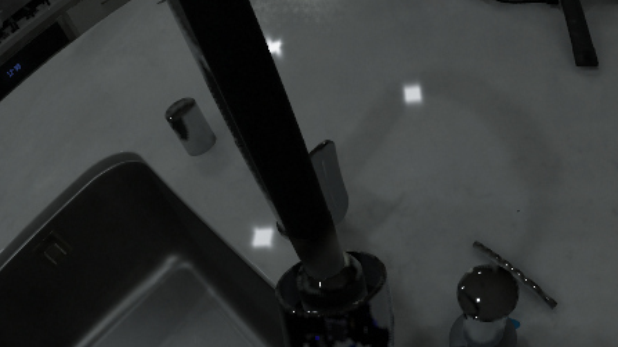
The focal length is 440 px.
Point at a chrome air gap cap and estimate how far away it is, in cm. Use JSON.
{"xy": [190, 125], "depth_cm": 50.3}
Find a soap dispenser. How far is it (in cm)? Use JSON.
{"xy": [487, 296], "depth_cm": 23.3}
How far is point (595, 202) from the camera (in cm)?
33.4
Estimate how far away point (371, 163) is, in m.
0.44
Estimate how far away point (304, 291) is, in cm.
12.6
